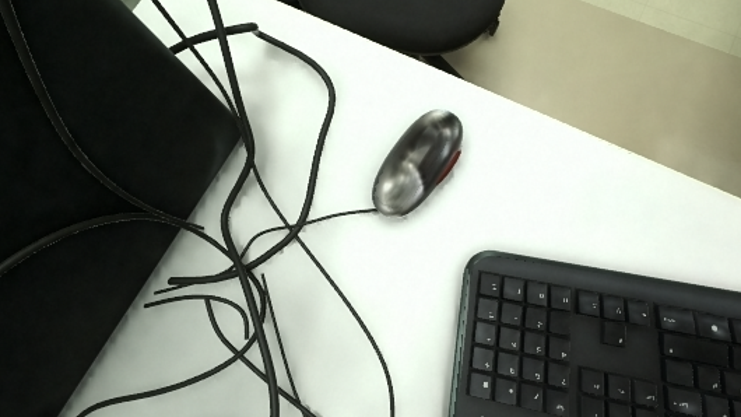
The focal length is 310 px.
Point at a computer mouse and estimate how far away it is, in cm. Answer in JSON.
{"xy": [401, 167], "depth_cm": 27.2}
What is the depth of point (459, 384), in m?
0.24
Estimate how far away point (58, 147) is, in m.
0.19
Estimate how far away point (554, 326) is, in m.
0.25
